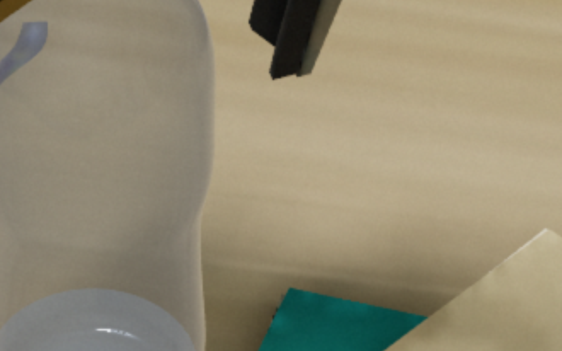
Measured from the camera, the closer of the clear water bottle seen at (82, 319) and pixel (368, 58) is the clear water bottle seen at (82, 319).
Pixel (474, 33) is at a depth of 1086 mm.
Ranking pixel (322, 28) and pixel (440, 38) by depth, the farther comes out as pixel (440, 38).
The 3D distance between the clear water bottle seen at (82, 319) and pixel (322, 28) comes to 115 mm.
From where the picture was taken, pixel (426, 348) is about 939 mm away.
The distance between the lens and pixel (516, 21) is 1092 mm.
